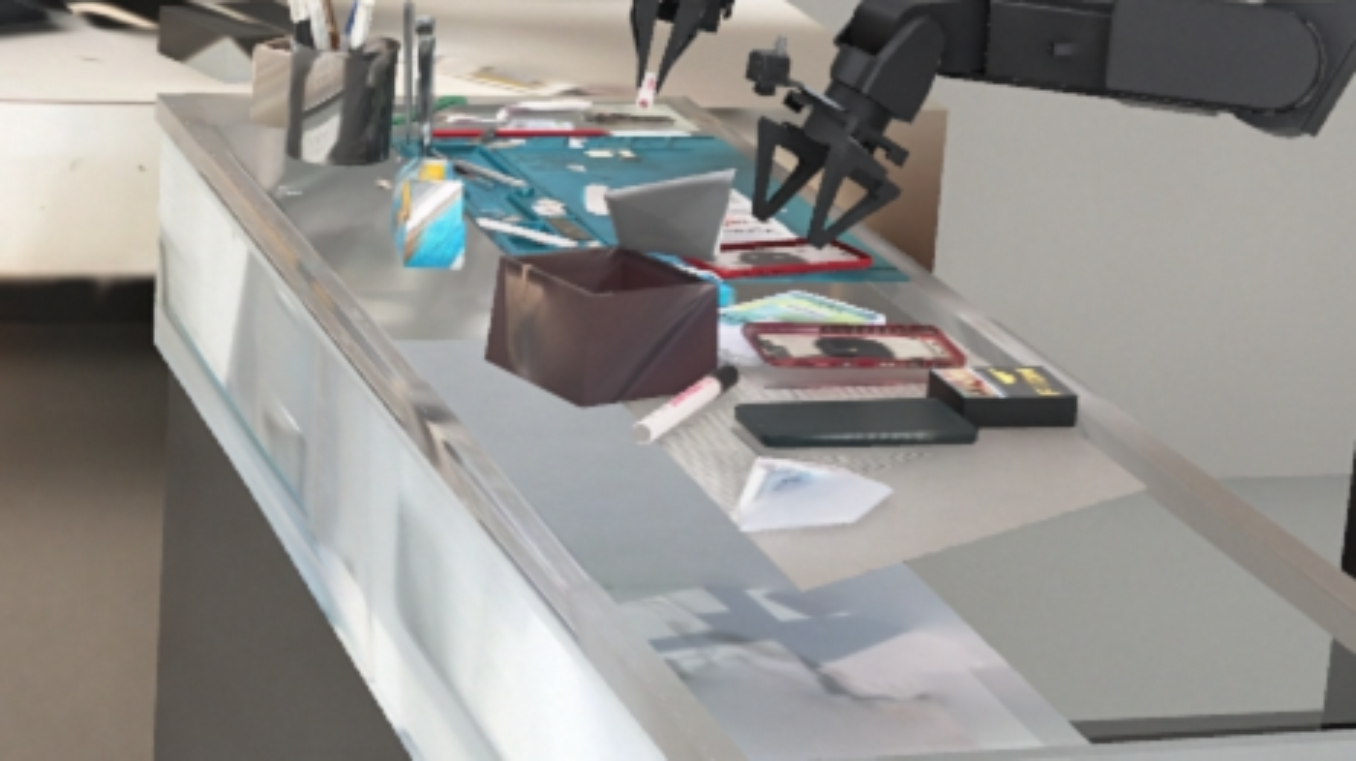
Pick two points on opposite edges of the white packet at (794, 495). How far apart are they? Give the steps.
True size ~ 9.4 cm
Endpoints: (743, 495), (887, 495)
Size in the image = 887 - 743 = 144 px
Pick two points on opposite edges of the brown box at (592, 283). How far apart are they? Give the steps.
True size ~ 15.7 cm
Endpoints: (496, 275), (719, 294)
Size in the image = sqrt((719 - 496)**2 + (294 - 275)**2) = 224 px
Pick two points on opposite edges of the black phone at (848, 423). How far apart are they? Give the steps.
True size ~ 15.6 cm
Endpoints: (743, 426), (966, 420)
Size in the image = sqrt((966 - 743)**2 + (426 - 420)**2) = 223 px
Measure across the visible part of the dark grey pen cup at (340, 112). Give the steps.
True size ~ 9.5 cm
Endpoints: (338, 165), (344, 52)
Size in the image = sqrt((344 - 338)**2 + (165 - 52)**2) = 113 px
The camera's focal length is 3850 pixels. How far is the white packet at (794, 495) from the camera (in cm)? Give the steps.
Depth = focal length * true size / size in the image = 3850 * 9.4 / 144 = 251.3 cm
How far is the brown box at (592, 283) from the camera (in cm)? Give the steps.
Depth = focal length * true size / size in the image = 3850 * 15.7 / 224 = 269.8 cm
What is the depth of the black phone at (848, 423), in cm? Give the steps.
Depth = focal length * true size / size in the image = 3850 * 15.6 / 223 = 269.3 cm
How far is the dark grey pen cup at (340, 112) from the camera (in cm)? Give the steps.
Depth = focal length * true size / size in the image = 3850 * 9.5 / 113 = 323.7 cm
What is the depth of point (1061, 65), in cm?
300.1
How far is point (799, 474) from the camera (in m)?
2.459
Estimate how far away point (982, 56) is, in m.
3.030
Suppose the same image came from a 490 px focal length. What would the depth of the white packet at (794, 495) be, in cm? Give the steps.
Depth = focal length * true size / size in the image = 490 * 9.4 / 144 = 32.0 cm
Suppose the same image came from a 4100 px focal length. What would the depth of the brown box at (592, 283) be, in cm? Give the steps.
Depth = focal length * true size / size in the image = 4100 * 15.7 / 224 = 287.4 cm
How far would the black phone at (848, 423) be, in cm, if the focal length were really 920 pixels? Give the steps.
Depth = focal length * true size / size in the image = 920 * 15.6 / 223 = 64.4 cm
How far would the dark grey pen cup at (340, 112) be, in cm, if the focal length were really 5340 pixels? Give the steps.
Depth = focal length * true size / size in the image = 5340 * 9.5 / 113 = 448.9 cm
